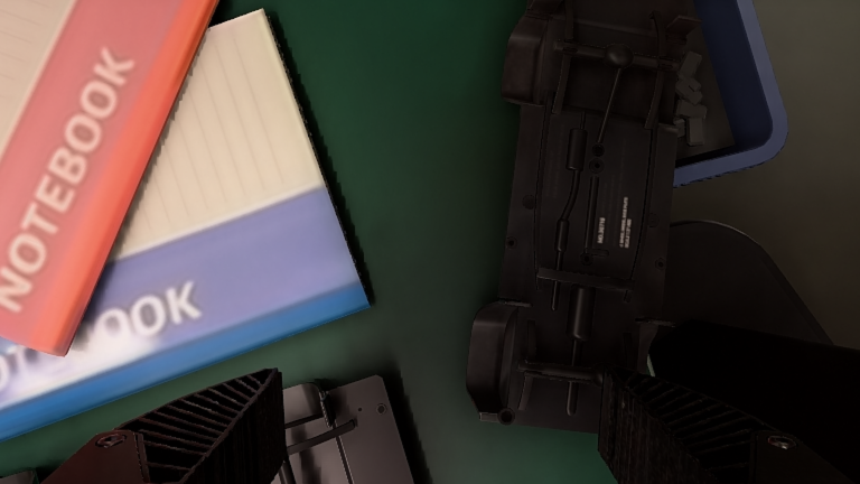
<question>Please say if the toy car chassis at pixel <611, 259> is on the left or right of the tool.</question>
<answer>right</answer>
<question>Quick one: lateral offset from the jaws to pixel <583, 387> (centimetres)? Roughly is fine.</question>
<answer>6 to the right</answer>
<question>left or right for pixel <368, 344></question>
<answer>left</answer>
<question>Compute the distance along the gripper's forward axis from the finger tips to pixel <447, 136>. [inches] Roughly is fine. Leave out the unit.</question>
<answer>3</answer>
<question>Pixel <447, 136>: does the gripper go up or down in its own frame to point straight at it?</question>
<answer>up</answer>
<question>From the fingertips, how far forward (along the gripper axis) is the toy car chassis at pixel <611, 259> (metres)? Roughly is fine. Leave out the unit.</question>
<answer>0.06</answer>
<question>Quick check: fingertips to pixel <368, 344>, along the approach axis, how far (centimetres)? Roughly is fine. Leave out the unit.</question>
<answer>7</answer>
